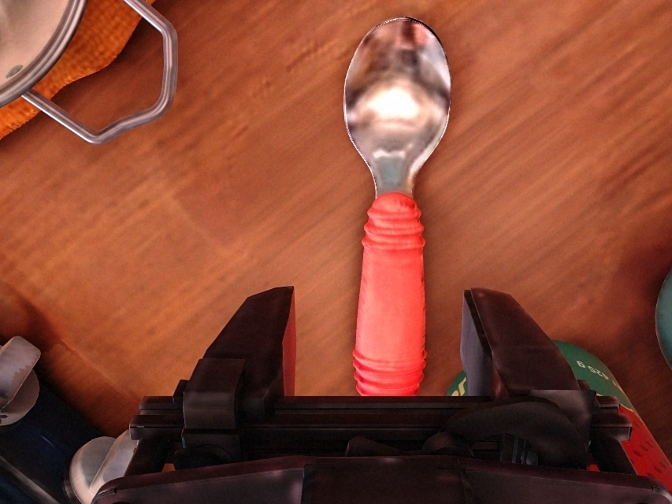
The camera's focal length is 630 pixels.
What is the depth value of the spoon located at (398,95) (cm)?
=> 18.2
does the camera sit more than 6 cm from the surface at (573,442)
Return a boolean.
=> true
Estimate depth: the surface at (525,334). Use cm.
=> 13.9
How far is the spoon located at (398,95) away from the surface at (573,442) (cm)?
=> 10.8
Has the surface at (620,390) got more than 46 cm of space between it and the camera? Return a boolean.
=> false
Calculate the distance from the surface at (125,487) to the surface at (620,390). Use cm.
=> 15.8
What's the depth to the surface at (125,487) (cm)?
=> 10.9
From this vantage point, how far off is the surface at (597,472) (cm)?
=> 10.8
